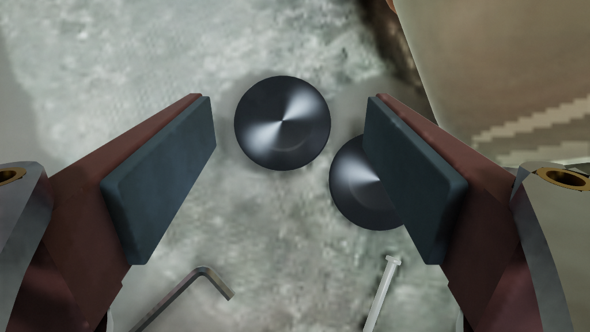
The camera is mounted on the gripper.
Question: How should I move — left/right, up/down — so the gripper aims at the spot at <263, 88>?
Answer: 13 millimetres left, 4 millimetres up

Question: What tool-frame translation puts the tip on the spot at <360, 171>?
Answer: 32 millimetres right, 29 millimetres down, 10 millimetres forward

Question: how much do we translate the arm in the plane at right angles to the fingers to target the spot at <288, 79>
Answer: 1 millimetre left, 8 millimetres up

Question: What's the range from the camera to the spot at <263, 88>?
Answer: 134 millimetres

Question: From fingertips to the black round cap located at <275, 104>, what's the distance?
Answer: 29 millimetres

Question: Suppose you drive the end effector forward by 83 millimetres. Would you still come up short of the spot at <288, 79>? Answer yes or no.
Answer: no

